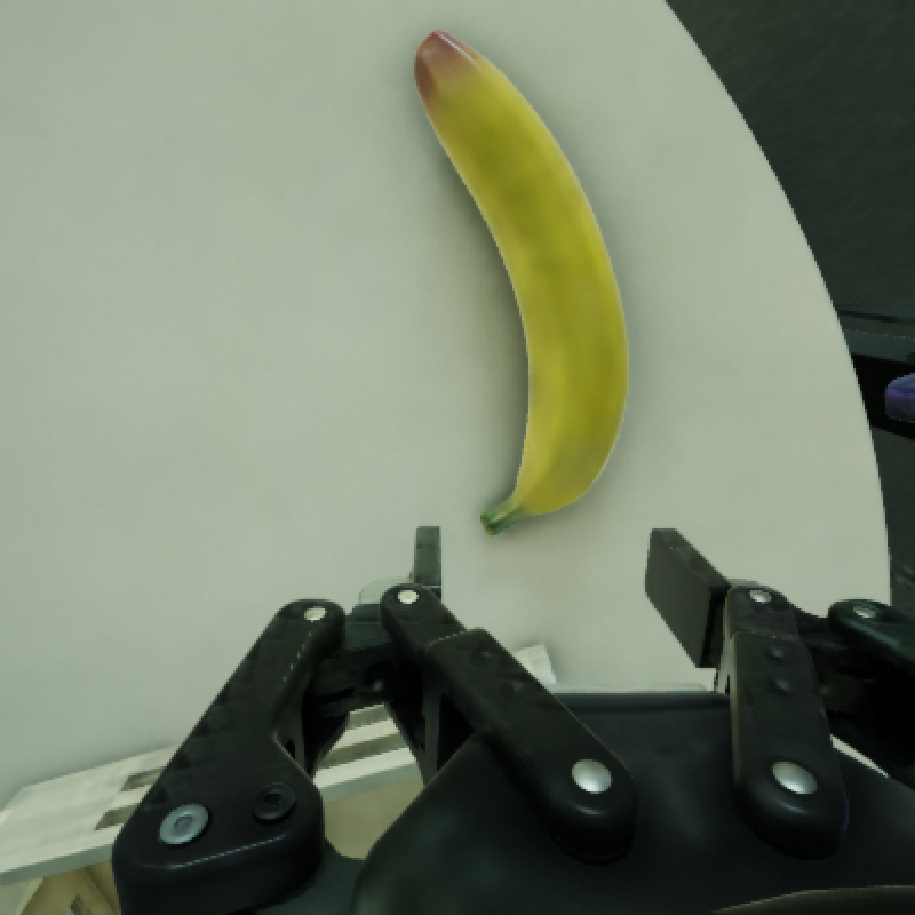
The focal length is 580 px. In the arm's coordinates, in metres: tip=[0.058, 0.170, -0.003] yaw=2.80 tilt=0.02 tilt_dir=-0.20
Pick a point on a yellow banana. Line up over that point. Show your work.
Yellow banana: at (545, 275)
Spot straight below the gripper: (510, 467)
Error right in the image: about 0.004 m
Error up in the image: about 0.080 m
Image right, in the arm's axes = (cos(yaw), sin(yaw)) = (cos(2.80), sin(2.80)) = (-0.942, 0.335)
Image up, in the arm's axes = (-sin(yaw), cos(yaw)) = (-0.335, -0.942)
Move = error right * image right + error up * image up = 0.004 * (-0.942, 0.335) + 0.080 * (-0.335, -0.942) = (-0.031, -0.074) m
New position = tip + move = (0.058, 0.170) + (-0.031, -0.074) = (0.027, 0.096) m
Distance to move = sqrt((-0.031)^2 + (-0.074)^2) = 0.080 m
Lined up before moving (within 0.02 m)? 0.080 >= 0.02, so no
